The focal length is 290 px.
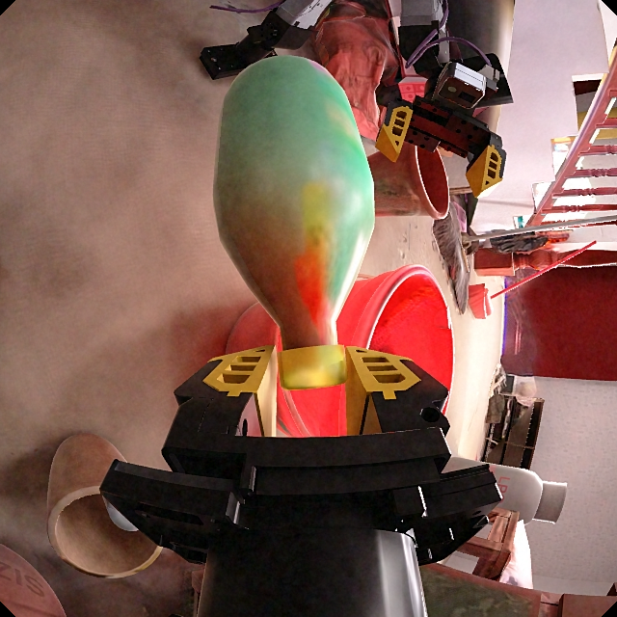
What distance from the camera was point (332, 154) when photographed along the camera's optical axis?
11.2 centimetres

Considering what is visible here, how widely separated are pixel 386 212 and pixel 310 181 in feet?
2.06

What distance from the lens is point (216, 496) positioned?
0.05 m

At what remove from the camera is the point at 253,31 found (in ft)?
1.17

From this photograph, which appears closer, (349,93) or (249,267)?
(249,267)

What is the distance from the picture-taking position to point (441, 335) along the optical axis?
1.483ft

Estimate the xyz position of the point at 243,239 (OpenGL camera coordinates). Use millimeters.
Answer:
(-27, 29, -118)

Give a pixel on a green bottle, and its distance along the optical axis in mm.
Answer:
(296,185), 107 mm

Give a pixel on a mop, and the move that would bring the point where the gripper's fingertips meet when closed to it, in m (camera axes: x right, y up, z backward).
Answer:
(453, 244), offset (0.663, 0.319, -1.060)

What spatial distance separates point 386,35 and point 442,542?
1.11 meters

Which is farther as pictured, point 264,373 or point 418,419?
point 264,373

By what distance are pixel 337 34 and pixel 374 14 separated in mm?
189

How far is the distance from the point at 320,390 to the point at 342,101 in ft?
0.76

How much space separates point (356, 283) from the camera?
14.18 inches

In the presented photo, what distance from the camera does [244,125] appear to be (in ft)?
0.38

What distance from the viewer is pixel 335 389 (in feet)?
0.84

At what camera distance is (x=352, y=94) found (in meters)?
0.66

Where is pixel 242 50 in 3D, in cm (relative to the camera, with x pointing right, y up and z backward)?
(-12.8, 50.0, -40.3)
